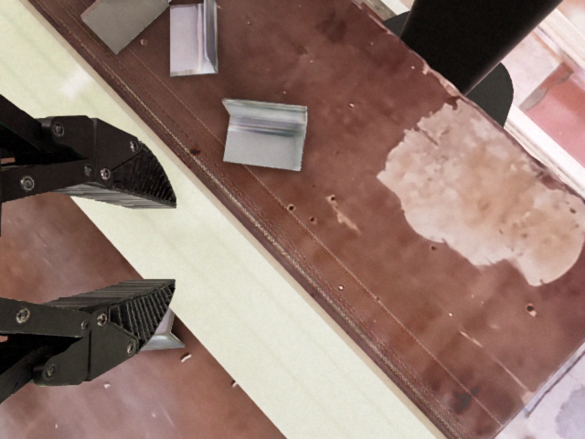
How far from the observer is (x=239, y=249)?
20.1 centimetres

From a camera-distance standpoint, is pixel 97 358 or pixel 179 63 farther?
pixel 179 63

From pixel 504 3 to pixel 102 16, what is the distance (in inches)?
15.97

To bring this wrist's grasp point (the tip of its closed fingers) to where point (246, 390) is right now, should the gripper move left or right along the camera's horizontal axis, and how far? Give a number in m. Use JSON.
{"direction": "right", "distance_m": 0.051}

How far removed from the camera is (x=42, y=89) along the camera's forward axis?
0.217 meters

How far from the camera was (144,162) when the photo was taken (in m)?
0.152

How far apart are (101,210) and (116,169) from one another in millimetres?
96

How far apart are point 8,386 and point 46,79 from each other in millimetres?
210

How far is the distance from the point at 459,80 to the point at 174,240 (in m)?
0.507

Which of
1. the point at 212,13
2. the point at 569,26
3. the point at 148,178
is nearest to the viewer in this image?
the point at 148,178

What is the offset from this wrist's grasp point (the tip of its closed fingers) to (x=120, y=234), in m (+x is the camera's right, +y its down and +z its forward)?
(-0.030, -0.004, 0.020)

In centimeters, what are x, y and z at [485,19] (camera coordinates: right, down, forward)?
(23.4, -24.2, 39.5)

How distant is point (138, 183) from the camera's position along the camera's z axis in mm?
146

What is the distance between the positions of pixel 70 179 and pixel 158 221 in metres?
0.102

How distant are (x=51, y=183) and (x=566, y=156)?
1218 mm

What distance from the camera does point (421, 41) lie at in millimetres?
504

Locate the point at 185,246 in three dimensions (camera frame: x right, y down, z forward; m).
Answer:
(-0.067, 0.017, 0.204)

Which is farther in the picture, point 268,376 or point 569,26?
point 569,26

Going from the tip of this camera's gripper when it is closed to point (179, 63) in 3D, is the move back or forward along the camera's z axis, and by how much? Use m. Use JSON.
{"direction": "forward", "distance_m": 0.066}

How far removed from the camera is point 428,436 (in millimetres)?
187

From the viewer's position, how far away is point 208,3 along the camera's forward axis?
23.5cm

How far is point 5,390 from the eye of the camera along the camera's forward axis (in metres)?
0.087

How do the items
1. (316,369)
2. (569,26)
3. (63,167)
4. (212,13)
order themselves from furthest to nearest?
(569,26)
(212,13)
(316,369)
(63,167)

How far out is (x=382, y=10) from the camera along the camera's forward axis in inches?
40.92

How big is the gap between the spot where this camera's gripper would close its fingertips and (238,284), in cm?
5.4

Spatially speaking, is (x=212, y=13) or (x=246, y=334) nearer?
(x=246, y=334)

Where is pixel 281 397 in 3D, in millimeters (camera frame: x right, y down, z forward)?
(-7, 105, 193)
